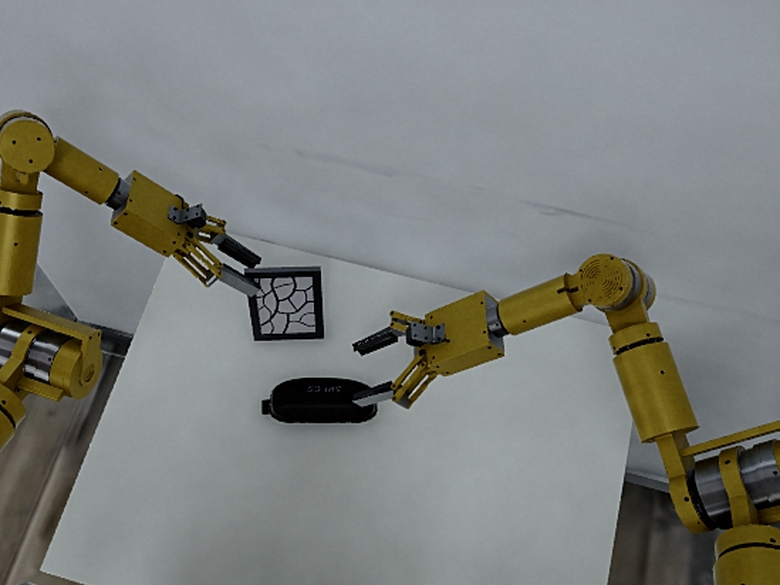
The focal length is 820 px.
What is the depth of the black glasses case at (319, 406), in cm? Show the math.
Actual span ≈ 7.0 cm
Opposite edges: (319, 378), (319, 423)
Span in the image = 423 - 378 = 45 px
Distance from the camera = focal length * actual span / span in the image = 820 * 7.0 / 45 = 127.6 cm
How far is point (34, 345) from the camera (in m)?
1.032
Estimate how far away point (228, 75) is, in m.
1.037
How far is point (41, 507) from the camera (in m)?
2.009
